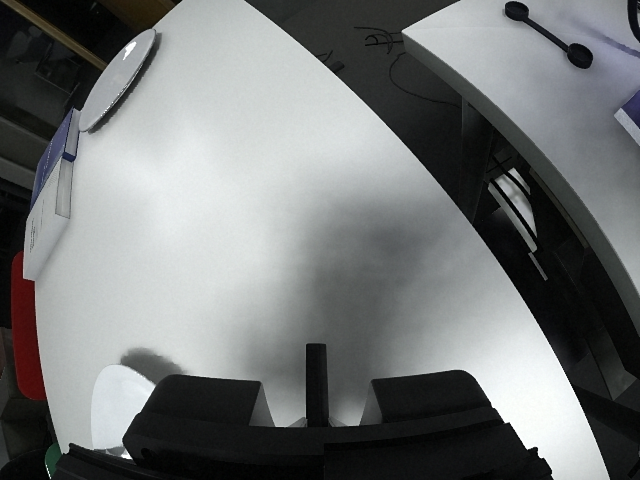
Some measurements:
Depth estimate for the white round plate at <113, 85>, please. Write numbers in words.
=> Five hundred twenty-seven millimetres
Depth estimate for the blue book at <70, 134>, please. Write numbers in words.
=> Five hundred twenty-nine millimetres
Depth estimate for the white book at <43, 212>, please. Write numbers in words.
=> Four hundred fifty-six millimetres
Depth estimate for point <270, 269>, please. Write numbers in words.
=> Two hundred thirty-seven millimetres
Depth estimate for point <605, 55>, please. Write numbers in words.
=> One hundred forty millimetres
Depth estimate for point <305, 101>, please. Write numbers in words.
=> Two hundred sixty-nine millimetres
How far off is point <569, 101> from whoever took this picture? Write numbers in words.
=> One hundred fifty-two millimetres
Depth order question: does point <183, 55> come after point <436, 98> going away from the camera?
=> No
